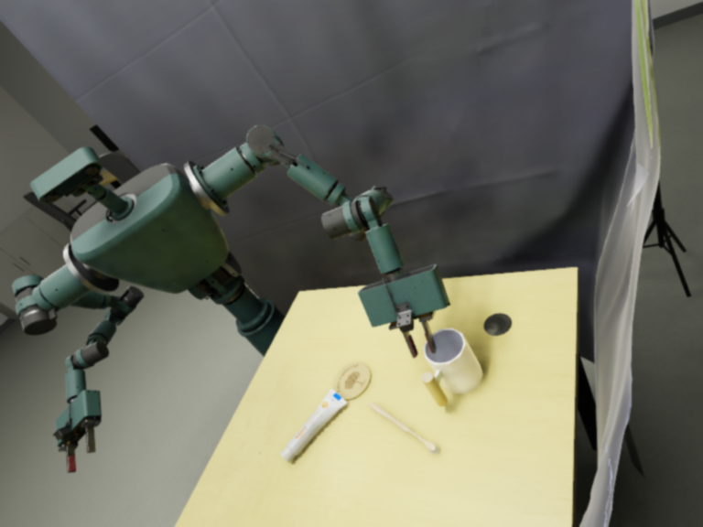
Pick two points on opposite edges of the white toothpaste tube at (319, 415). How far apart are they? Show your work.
Physical size ≈ 15.3 cm
Edges: (289, 448), (339, 395)
Size in pixels = √((339 - 289)² + (448 - 395)²) = 73 px
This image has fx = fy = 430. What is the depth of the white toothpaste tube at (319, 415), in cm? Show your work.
Depth = focal length · physical size / size in pixels = 430 · 15.3 / 73 = 90.1 cm
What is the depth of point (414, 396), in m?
0.896
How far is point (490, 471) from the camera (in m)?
0.722
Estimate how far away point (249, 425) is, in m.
1.070
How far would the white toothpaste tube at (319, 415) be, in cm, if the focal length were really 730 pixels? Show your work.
Depth = focal length · physical size / size in pixels = 730 · 15.3 / 73 = 153.0 cm
